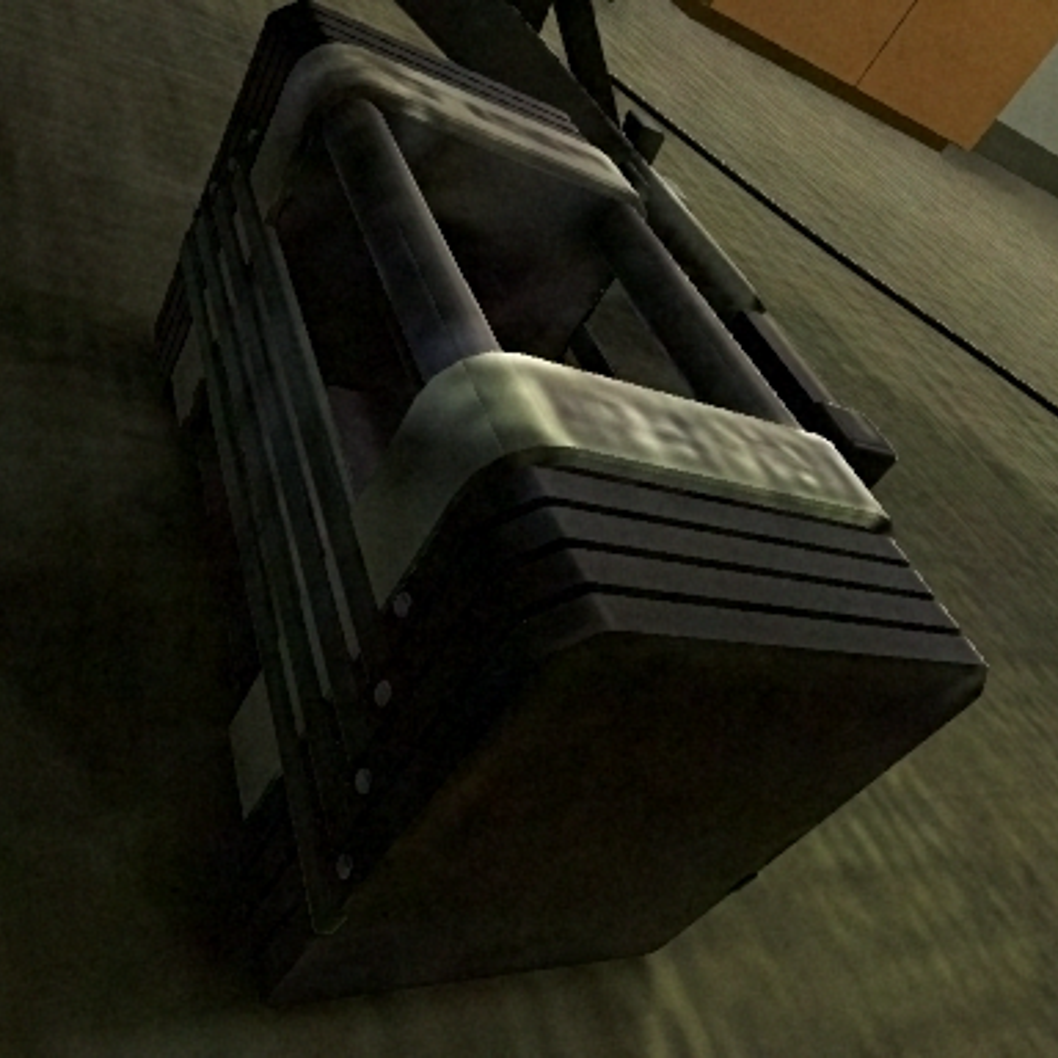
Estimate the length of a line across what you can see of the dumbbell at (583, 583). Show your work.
Real size ≈ 31.6 cm
Endpoints: (506, 85), (641, 955)
Apparent size = √((641 − 506)² + (955 − 85)²) = 880 px
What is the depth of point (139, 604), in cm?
34.4
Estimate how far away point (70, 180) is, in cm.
51.6
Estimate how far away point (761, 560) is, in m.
0.229
